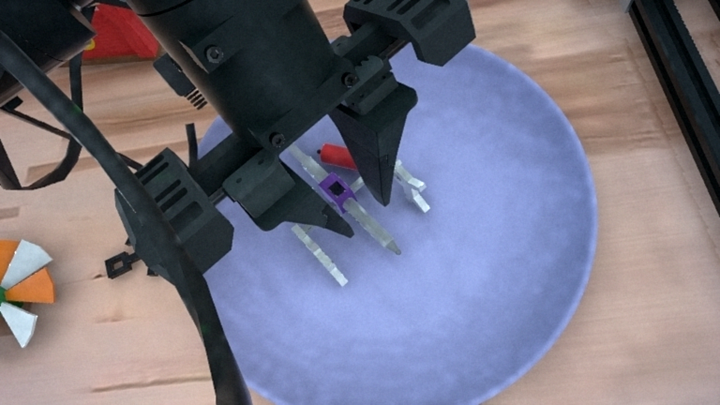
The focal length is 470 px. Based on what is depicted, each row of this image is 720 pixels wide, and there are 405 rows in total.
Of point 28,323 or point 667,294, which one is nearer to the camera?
point 667,294

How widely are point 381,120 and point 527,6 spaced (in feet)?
0.735

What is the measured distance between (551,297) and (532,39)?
0.199 m

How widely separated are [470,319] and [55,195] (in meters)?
0.324

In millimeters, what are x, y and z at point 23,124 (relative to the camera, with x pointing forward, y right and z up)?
(402, -286, 67)

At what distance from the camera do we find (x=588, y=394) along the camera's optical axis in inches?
10.21

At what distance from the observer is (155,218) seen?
0.096 metres

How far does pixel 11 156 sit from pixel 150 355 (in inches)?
8.72

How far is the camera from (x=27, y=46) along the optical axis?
13.8cm

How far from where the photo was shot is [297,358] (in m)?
0.279

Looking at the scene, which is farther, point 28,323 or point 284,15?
point 28,323

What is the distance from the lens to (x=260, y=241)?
0.319 metres

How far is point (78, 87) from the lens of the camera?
0.216m

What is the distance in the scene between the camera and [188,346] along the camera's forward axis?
1.001ft

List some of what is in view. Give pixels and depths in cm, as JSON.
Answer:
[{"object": "fan", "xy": [12, 266], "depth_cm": 32.7}, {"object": "spindle", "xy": [335, 186], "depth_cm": 30.0}]

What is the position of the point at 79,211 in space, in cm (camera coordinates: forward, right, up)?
(35.9, -21.3, -0.7)

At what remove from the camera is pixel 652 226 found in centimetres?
28.8

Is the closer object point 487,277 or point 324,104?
point 324,104
